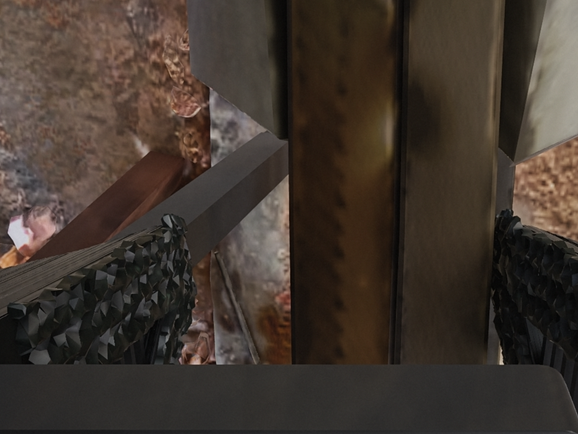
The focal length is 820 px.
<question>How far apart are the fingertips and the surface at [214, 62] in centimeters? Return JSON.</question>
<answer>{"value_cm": 4.8}</answer>
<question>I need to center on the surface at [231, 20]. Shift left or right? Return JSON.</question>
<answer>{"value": "left"}</answer>
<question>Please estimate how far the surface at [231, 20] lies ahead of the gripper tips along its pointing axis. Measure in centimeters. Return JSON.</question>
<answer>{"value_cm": 1.7}</answer>
